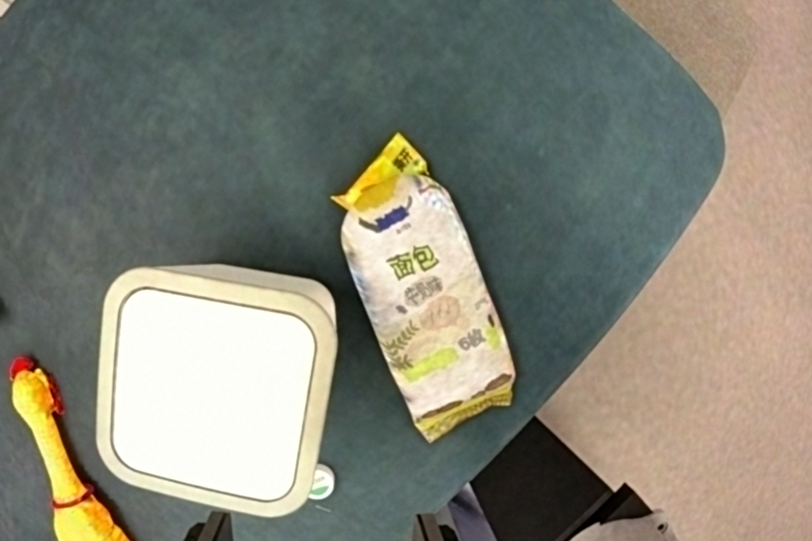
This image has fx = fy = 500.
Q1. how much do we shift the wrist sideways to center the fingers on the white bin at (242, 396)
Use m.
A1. 0.047 metres left

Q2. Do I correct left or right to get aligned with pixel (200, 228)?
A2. left

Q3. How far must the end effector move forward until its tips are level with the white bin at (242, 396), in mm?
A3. approximately 96 millimetres

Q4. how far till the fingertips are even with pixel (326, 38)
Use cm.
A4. approximately 25.4 centimetres

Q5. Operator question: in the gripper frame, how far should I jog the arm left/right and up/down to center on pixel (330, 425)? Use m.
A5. 0.001 metres right, 0.050 metres down

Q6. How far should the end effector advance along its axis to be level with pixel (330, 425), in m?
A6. approximately 0.255 metres

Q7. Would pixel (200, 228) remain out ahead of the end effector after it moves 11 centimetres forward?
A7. yes

